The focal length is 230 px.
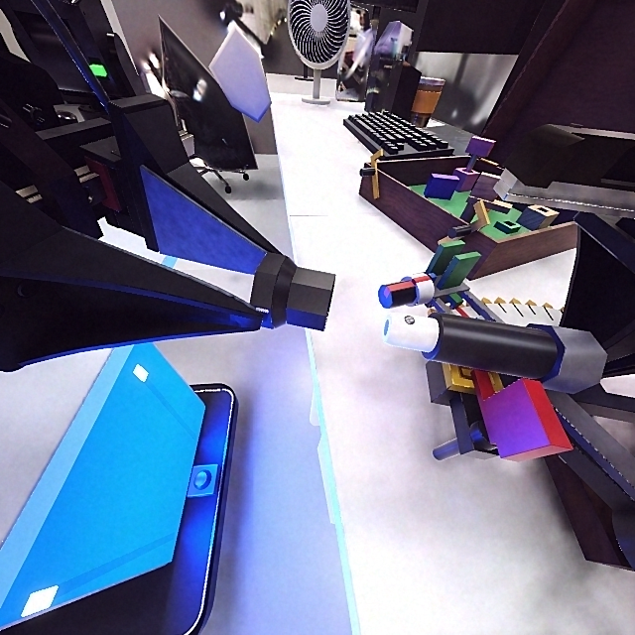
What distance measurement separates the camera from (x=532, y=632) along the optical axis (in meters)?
0.085

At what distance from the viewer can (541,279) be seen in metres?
0.232

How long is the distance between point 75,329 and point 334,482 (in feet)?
0.410

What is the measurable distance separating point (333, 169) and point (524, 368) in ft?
1.434

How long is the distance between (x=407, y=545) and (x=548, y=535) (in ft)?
0.216

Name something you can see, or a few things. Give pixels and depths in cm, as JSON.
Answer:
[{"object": "cup", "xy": [418, 114], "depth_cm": 70.9}, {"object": "black cylinder", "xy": [515, 351], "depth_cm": 8.2}, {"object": "desk fan", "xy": [322, 29], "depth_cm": 76.0}]

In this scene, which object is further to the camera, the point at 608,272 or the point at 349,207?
the point at 349,207

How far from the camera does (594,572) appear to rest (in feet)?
0.315

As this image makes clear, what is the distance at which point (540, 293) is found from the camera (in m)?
0.217

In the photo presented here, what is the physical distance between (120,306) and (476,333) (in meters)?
0.127

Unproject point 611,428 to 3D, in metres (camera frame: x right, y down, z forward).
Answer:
(0.177, 0.067, 0.137)

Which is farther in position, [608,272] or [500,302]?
[500,302]

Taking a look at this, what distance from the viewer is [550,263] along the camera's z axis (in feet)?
0.831

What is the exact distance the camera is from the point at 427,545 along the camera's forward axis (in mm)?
98

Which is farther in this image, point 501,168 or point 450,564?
point 501,168

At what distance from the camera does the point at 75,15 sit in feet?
0.644

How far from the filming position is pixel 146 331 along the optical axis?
3.19 inches

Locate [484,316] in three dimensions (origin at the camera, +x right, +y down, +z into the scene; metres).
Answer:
(0.096, -0.001, 0.132)
